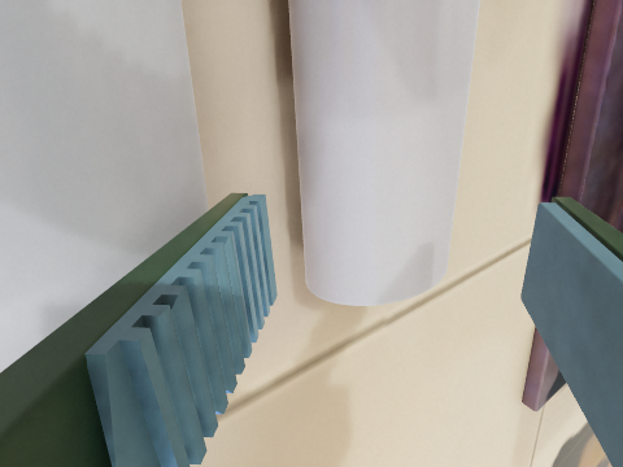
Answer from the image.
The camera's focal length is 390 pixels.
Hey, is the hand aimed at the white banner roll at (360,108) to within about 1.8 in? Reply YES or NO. YES
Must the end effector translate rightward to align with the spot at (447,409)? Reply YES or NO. YES
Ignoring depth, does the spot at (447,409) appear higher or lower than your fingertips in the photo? The spot at (447,409) is lower in the photo.
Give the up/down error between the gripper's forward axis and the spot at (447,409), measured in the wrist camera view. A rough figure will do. Estimate: 7 in down.
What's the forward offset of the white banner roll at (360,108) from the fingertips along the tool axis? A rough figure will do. Around 1 in forward.
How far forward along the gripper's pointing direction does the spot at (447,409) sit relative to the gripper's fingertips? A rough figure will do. The spot at (447,409) is 5 in ahead.
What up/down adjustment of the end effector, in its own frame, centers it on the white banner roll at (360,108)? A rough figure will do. The gripper should go 1 in up.
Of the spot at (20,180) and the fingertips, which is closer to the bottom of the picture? The fingertips are closer to the bottom edge than the spot at (20,180).
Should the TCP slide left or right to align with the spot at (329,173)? Easy: left.
